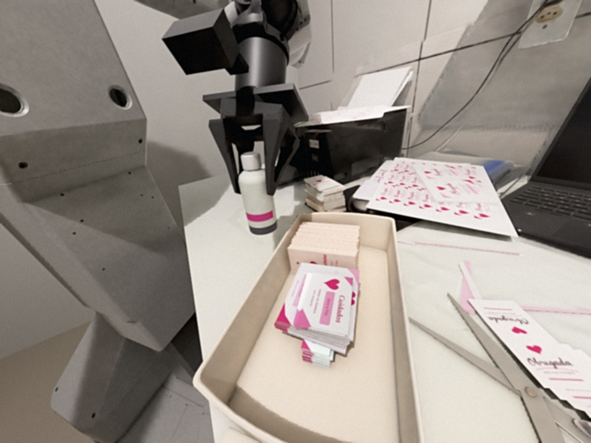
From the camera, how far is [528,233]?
0.302 metres

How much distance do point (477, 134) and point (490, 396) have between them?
72.9cm

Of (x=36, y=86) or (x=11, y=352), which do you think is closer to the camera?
(x=36, y=86)

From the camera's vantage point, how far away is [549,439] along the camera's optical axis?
5.34 inches

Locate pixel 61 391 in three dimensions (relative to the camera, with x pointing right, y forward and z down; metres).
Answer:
(-0.654, 0.561, 0.476)

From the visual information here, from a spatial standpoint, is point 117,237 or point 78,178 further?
point 117,237

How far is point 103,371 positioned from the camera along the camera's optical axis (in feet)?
1.808

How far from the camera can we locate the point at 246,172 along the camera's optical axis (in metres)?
0.220

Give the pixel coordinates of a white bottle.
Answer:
(262, 203)

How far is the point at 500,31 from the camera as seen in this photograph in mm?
508

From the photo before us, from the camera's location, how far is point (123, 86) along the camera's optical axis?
0.312 m

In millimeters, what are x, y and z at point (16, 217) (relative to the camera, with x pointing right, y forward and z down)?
(-410, 296, -6)

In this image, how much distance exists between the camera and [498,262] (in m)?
0.275

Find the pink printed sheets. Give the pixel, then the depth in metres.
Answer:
(445, 184), 0.429 metres

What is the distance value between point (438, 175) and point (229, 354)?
1.761 feet

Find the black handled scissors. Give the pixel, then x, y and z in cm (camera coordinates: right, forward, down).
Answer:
[535,399], at (18.3, 15.3, 13.6)

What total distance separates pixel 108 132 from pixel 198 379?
0.367m

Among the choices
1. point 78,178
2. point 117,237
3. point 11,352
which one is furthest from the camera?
point 11,352

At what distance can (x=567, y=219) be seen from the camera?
314 millimetres

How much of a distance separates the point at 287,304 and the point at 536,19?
0.794 meters
